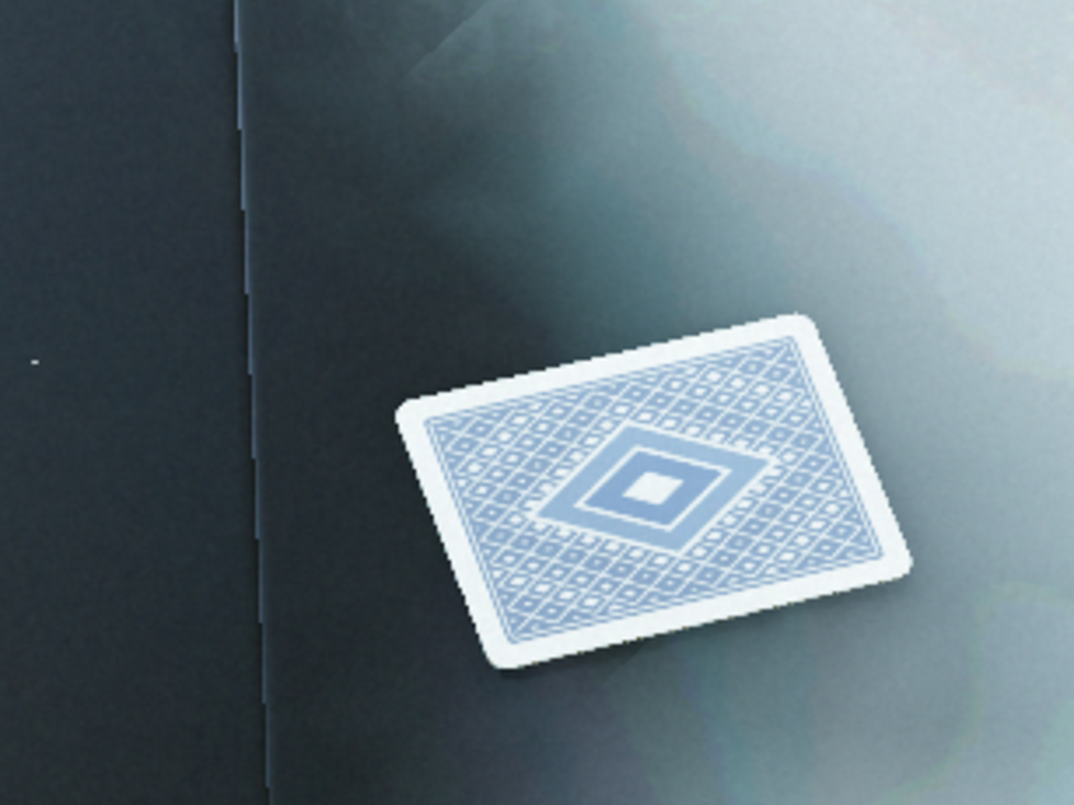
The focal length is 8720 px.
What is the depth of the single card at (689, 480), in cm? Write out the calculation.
Real size: about 8.9 cm
Edges: (442, 538), (862, 441)
Size in pixels = sqrt((862 - 442)^2 + (538 - 441)^2) = 431 px
Depth = focal length * real size / size in pixels = 8720 * 8.9 / 431 = 180.1 cm
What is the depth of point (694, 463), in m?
1.73
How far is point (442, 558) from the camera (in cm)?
172.1
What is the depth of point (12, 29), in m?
1.78
